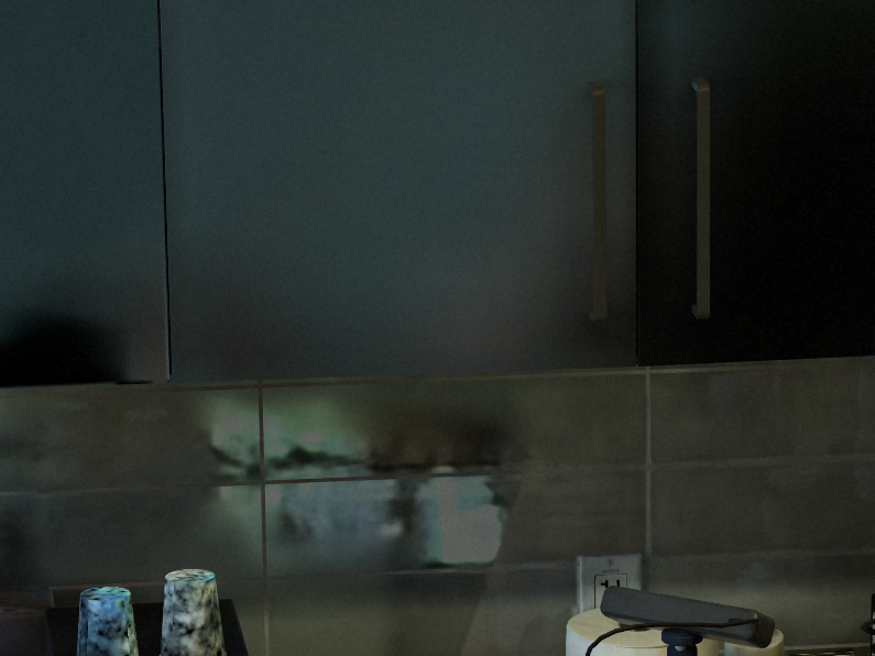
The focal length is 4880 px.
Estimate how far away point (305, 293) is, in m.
4.645
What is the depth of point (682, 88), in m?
4.649
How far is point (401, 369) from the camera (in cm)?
468.3
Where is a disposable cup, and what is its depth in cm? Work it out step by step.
Position in the image: (195, 601)
Edge pixels: (162, 618), (221, 618)
Span in pixels = 221 - 162 = 59 px
Real span ≈ 5.6 cm
Distance = focal length × real span / span in pixels = 4880 × 5.6 / 59 = 463.2 cm
